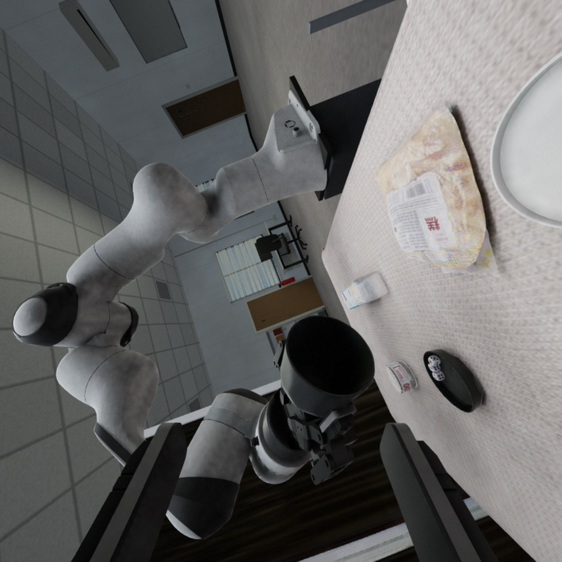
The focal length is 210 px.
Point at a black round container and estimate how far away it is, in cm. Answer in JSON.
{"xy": [327, 376], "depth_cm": 22.8}
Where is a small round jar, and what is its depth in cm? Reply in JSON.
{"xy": [401, 382], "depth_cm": 43.3}
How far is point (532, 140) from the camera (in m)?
0.074
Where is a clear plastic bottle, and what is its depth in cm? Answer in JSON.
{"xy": [364, 290], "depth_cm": 40.2}
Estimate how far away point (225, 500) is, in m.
0.281
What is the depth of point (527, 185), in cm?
8.0
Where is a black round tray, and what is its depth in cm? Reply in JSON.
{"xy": [458, 388], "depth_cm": 29.5}
